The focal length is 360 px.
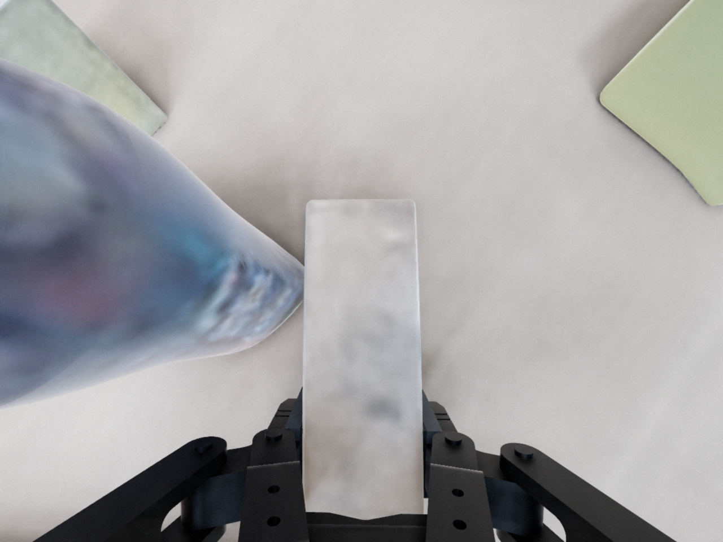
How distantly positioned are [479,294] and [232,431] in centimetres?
14.1

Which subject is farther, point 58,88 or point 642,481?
point 642,481

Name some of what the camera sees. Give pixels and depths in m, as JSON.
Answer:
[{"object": "small white box", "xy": [370, 446], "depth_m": 0.110}]

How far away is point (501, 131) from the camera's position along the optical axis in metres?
0.196

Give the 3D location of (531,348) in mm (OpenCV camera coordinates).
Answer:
(86, 39, 182)

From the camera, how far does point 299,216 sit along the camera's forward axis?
19.1 centimetres

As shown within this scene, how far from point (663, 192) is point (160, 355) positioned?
0.799ft

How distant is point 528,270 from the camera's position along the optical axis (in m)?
0.187

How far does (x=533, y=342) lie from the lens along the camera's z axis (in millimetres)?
183

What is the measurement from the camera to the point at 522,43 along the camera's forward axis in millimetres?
202

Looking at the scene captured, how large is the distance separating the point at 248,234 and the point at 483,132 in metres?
0.138

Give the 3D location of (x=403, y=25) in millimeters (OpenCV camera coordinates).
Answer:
(23, -138, 203)

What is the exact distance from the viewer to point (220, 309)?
114 mm

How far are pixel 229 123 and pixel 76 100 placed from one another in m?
0.141

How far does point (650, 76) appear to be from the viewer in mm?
166

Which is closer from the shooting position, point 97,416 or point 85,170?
point 85,170

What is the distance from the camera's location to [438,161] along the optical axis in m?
0.194

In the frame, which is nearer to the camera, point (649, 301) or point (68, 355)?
point (68, 355)
